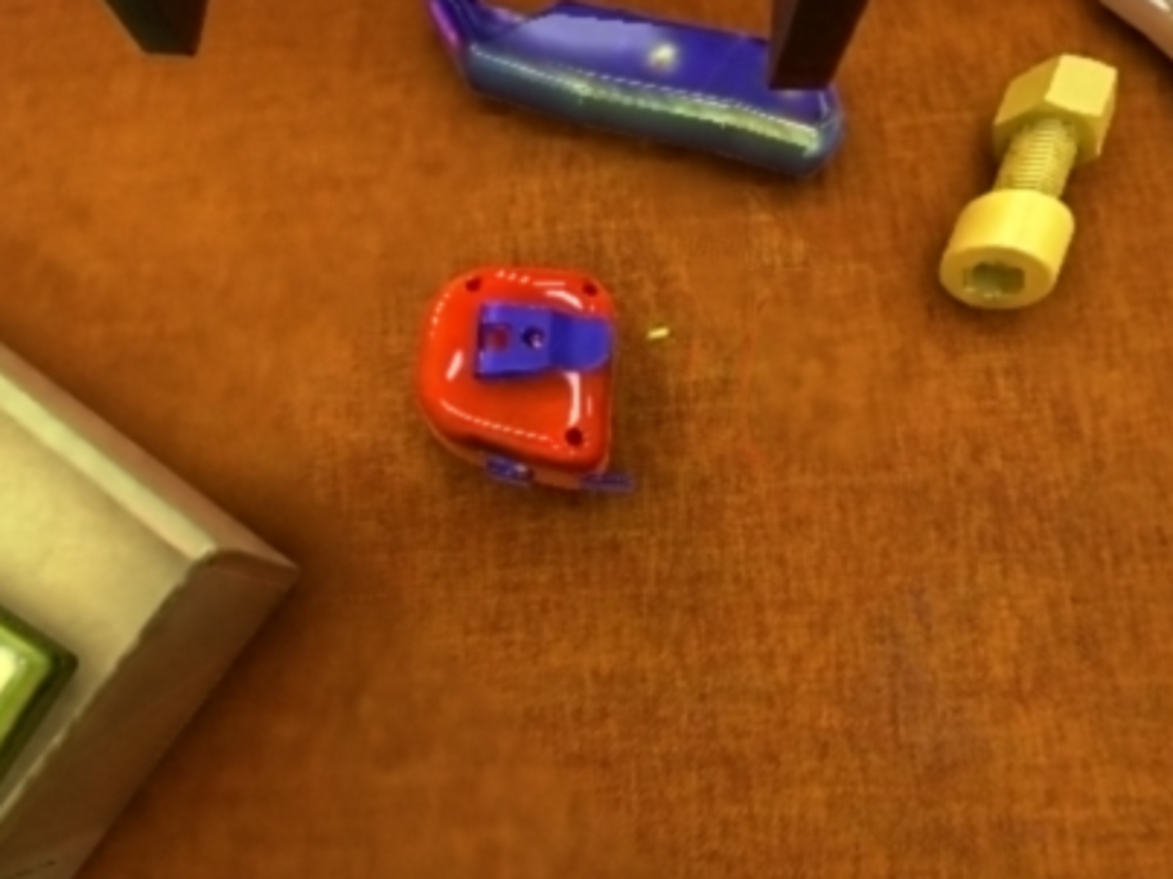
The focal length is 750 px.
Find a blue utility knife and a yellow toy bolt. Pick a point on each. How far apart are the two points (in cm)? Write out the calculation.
Blue utility knife: at (548, 59), depth ≈ 22.9 cm
Yellow toy bolt: at (1002, 254), depth ≈ 19.6 cm
Difference across the image ≈ 13.7 cm
Depth difference = 22.9 - 19.6 = 3.3 cm
Distance = sqrt(difference across the image^2 + depth difference^2) = sqrt(13.7^2 + 3.3^2) = 14.1 cm
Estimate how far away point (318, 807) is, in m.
0.20
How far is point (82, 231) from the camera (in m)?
0.25
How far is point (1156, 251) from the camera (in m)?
0.22
